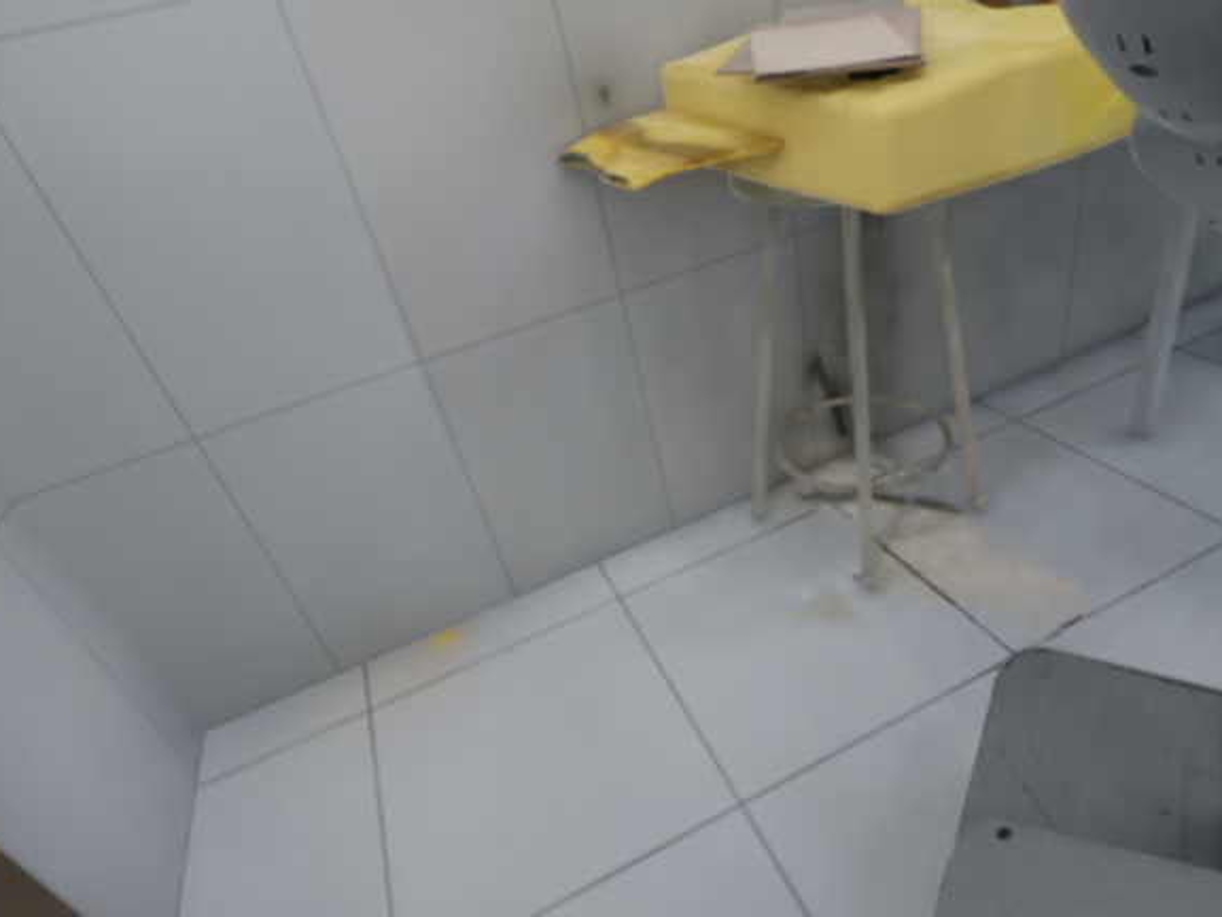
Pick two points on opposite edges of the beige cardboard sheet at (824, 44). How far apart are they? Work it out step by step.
Real size: about 15.5 cm
Edge pixels: (753, 55), (899, 34)
Size in the image = sqrt((899 - 753)^2 + (55 - 34)^2) = 148 px
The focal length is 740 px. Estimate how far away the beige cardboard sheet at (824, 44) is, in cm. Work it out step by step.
Distance = focal length * real size / size in the image = 740 * 15.5 / 148 = 77.5 cm
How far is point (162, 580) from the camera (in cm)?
110.6
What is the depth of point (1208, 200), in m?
0.434
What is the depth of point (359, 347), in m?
1.068
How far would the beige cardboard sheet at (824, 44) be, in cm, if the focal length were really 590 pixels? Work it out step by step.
Distance = focal length * real size / size in the image = 590 * 15.5 / 148 = 61.8 cm
